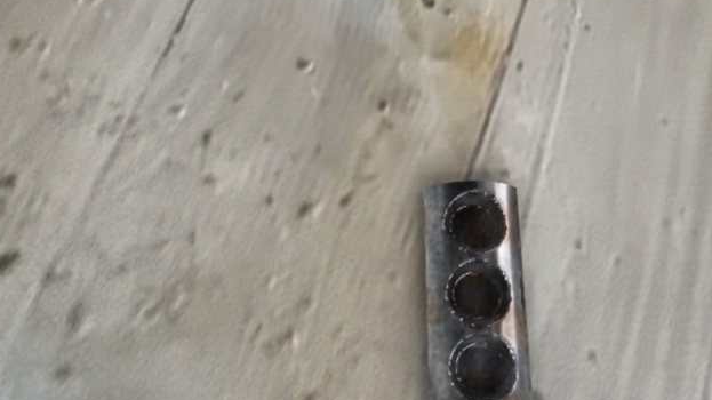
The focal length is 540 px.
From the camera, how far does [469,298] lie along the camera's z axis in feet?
0.575

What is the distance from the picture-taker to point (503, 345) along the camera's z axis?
166 mm

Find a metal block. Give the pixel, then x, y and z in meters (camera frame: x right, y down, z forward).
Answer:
(466,234), at (0.037, 0.012, 0.181)

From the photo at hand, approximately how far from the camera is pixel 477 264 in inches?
6.84

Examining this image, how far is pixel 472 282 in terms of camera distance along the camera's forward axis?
17.7 centimetres

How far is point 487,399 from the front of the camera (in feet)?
0.531

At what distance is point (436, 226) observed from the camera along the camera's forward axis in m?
0.180

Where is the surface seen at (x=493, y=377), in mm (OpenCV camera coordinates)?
(43, 56, 168)

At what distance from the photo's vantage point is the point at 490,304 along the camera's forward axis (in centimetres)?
17.4

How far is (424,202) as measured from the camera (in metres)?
0.185

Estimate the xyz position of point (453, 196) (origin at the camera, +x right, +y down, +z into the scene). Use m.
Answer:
(0.032, -0.001, 0.179)

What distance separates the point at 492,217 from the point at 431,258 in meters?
0.026

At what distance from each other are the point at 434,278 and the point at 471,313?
16mm
